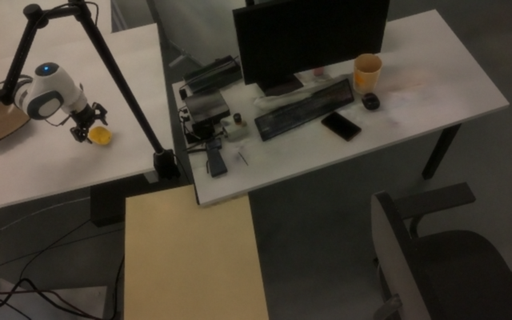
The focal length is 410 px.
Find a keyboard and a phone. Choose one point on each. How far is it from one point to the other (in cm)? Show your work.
Keyboard: at (278, 117), depth ≈ 158.9 cm
Phone: at (346, 134), depth ≈ 152.1 cm
Offset across the image ≈ 26.0 cm
Depth offset = 158.9 - 152.1 = 6.8 cm
Distance = √(offset across the image² + depth offset²) = √(26.0² + 6.8²) = 26.9 cm
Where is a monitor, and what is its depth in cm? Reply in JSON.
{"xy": [293, 24], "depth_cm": 137.9}
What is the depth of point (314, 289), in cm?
195.2
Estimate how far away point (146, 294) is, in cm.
131.6
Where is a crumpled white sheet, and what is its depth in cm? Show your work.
Pixel: (279, 102)
Edges: (253, 104), (305, 98)
Apparent size = √((305 - 253)² + (104 - 98)²) = 52 px
Real size ≈ 20.9 cm
Depth = focal length · real size / apparent size = 410 · 20.9 / 52 = 164.8 cm
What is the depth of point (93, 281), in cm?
208.3
